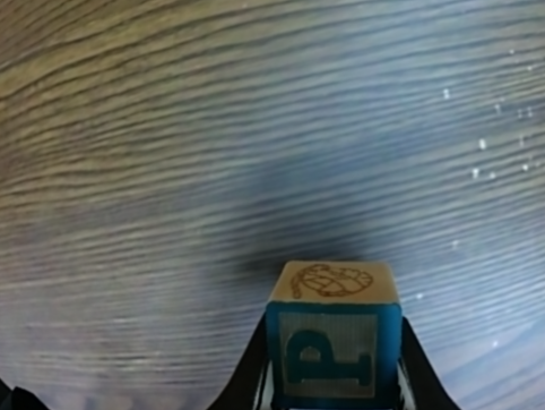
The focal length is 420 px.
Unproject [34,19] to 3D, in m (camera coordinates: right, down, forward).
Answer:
(-0.110, -0.075, 0.155)

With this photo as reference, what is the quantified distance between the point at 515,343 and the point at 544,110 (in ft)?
0.32

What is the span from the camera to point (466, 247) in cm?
14.4

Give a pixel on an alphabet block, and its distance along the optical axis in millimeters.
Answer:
(353,330), 89 millimeters

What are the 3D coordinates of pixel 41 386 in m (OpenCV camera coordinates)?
(-0.131, 0.104, 0.199)

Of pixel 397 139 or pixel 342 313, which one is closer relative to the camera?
pixel 342 313

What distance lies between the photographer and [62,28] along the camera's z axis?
0.502 ft

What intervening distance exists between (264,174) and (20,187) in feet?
0.38

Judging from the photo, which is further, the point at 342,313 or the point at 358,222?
the point at 358,222

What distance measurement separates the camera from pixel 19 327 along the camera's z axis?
192 millimetres

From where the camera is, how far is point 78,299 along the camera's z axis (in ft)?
0.58

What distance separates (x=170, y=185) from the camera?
0.517ft

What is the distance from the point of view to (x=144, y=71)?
15.0cm

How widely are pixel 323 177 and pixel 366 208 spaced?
0.062 feet

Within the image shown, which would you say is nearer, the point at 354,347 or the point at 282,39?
the point at 354,347

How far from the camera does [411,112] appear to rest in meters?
0.14

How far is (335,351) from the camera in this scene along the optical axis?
0.299 ft

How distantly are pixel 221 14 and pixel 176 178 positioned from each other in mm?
63
